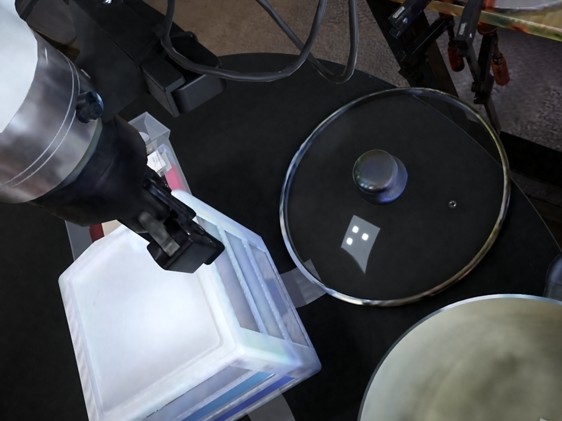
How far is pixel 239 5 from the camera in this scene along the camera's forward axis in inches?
79.27

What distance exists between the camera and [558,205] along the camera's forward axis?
1295mm

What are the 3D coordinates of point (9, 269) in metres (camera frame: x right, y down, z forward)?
(-0.448, 0.098, 0.934)

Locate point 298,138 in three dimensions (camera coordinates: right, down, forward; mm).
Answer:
(23, -96, 755)

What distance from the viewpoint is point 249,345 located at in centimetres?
50.8

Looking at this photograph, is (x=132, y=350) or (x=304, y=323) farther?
(x=304, y=323)

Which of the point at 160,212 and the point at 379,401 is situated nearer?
the point at 160,212

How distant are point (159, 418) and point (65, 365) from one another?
11.54 inches

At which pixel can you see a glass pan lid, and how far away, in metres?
[366, 220], 0.636 metres

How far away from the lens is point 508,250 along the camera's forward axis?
1.915 feet

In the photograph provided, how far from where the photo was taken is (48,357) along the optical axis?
828 mm

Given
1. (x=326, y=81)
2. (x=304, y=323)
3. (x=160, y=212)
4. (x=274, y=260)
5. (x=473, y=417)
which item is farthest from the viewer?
(x=326, y=81)

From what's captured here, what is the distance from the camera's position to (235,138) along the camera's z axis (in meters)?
0.805

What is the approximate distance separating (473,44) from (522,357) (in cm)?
119.0

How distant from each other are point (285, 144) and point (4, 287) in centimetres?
53.3

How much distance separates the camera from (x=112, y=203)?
1.123 ft

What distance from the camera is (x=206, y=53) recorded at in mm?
307

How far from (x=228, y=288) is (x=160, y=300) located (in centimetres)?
7.4
